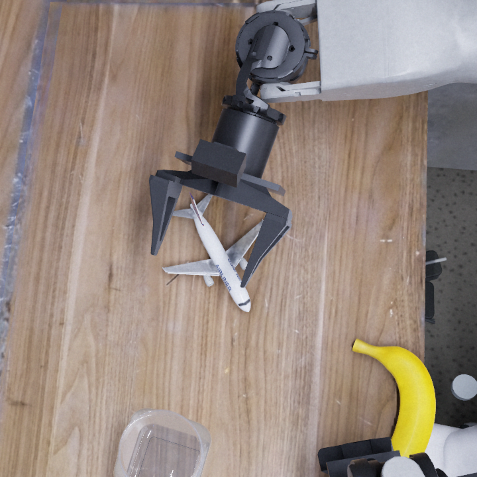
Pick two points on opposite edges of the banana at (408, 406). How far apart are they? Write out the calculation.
Real span ≈ 11.3 cm
Endpoints: (384, 346), (426, 448)
Span in pixels = √((426 - 384)² + (448 - 346)²) = 110 px
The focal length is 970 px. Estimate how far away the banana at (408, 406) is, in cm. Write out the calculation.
Distance = focal length × real span / span in pixels = 970 × 11.3 / 110 = 99.6 cm
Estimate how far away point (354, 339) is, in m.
1.060
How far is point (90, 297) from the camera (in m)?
1.118
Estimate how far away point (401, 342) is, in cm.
105.2
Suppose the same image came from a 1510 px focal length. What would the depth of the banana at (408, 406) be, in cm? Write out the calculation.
Distance = focal length × real span / span in pixels = 1510 × 11.3 / 110 = 155.1 cm
